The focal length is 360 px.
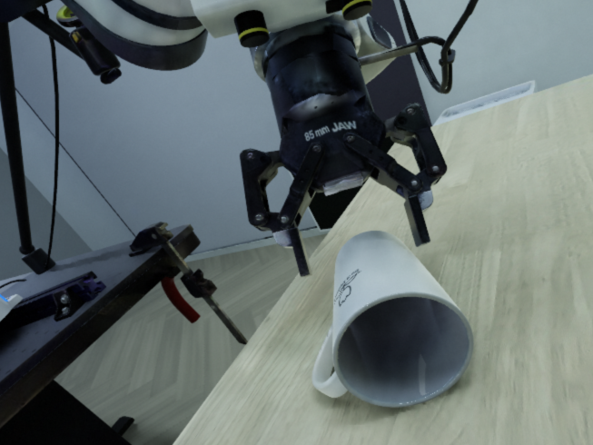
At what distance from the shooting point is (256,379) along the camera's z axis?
31.7 centimetres

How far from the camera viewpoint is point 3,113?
2.058 ft

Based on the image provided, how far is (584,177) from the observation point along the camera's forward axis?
340mm

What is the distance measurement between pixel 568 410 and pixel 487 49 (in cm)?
162.0

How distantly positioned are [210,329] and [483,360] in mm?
1911

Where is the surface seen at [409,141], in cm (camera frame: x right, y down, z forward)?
(9.1, -6.2, 28.6)

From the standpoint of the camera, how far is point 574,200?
31.7 cm

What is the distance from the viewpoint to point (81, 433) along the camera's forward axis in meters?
0.503

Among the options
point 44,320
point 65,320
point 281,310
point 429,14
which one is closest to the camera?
point 281,310

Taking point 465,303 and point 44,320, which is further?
point 44,320

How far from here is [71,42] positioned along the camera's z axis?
1.755 feet

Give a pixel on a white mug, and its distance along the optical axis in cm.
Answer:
[376,306], 31.2 cm

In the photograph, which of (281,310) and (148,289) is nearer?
(281,310)

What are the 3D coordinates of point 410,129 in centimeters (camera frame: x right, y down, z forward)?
(8.6, -6.7, 26.9)

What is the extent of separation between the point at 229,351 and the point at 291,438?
1.548 meters

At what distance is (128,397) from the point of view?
176.6 centimetres

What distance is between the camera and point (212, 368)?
1.629 m

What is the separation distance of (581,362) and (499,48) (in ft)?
5.201
